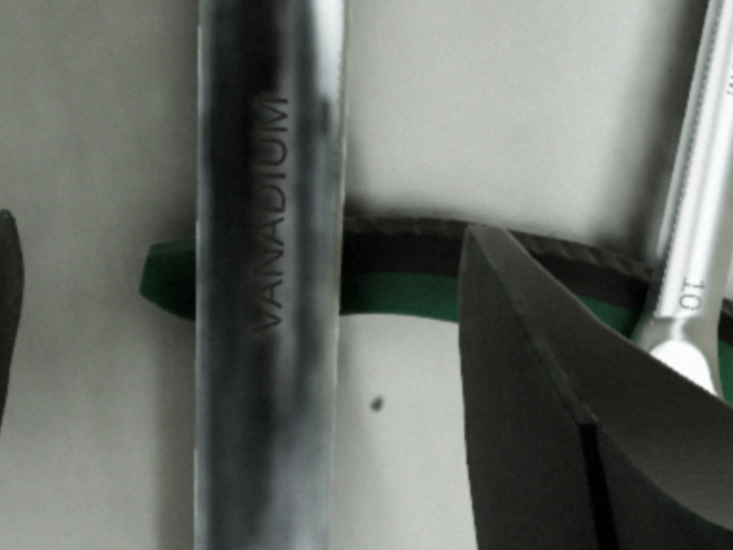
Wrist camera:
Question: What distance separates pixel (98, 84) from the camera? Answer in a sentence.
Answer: Pixel (98, 84) lies at roughly 0.185 metres from the camera.

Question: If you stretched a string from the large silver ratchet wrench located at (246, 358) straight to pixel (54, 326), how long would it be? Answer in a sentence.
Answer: Pixel (54, 326) lies at a distance from the large silver ratchet wrench located at (246, 358) of about 0.038 metres.

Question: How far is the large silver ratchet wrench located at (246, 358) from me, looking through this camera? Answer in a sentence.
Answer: Measured from the camera, the large silver ratchet wrench located at (246, 358) is 0.175 metres away.

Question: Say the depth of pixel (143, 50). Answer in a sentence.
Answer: Measured from the camera, pixel (143, 50) is 0.184 metres away.

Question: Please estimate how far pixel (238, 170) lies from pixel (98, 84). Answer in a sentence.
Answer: Going straight from pixel (238, 170) to pixel (98, 84) covers 0.031 metres.

